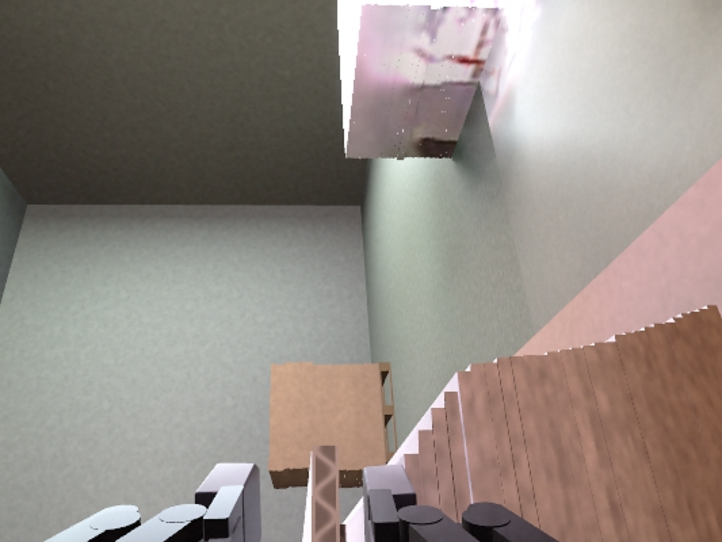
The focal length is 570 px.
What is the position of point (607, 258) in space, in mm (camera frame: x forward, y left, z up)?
(1846, -789, 41)

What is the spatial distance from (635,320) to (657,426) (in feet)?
0.66

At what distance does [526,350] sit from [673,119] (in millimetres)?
1265

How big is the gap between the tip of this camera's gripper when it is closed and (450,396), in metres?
0.07

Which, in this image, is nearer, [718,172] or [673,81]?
[718,172]

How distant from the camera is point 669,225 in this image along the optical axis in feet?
1.12

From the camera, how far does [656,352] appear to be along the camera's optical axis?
0.688 feet

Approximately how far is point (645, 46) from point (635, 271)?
1.55 metres

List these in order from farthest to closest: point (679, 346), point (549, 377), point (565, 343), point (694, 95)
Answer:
point (694, 95) → point (565, 343) → point (679, 346) → point (549, 377)

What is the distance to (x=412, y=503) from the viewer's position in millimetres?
98

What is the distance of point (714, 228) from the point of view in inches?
12.09

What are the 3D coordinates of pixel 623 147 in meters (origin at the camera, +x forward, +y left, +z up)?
(1.753, -0.798, 0.377)

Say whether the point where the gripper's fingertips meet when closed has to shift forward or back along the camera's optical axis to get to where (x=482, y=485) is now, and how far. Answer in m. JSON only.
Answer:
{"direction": "forward", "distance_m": 0.051}

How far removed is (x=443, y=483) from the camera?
16.6 centimetres

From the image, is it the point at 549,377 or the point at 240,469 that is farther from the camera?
the point at 549,377

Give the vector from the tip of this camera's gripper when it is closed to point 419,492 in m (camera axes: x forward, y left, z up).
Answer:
(0.047, -0.027, -0.016)

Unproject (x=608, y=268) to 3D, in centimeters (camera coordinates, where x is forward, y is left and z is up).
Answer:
(40.9, -17.6, 0.1)

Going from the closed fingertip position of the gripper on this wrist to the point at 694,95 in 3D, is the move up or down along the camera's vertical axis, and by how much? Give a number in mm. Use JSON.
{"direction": "up", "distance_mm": 486}

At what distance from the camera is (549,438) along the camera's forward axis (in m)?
0.18

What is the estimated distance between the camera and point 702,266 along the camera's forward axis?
12.45 inches

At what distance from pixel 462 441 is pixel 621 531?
2.11 inches

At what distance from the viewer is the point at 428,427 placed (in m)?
0.18

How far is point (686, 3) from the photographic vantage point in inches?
58.05

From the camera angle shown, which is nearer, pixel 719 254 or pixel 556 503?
pixel 556 503

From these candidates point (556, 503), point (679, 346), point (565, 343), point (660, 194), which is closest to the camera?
point (556, 503)

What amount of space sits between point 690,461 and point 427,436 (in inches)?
3.63

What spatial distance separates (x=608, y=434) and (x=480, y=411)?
0.148ft
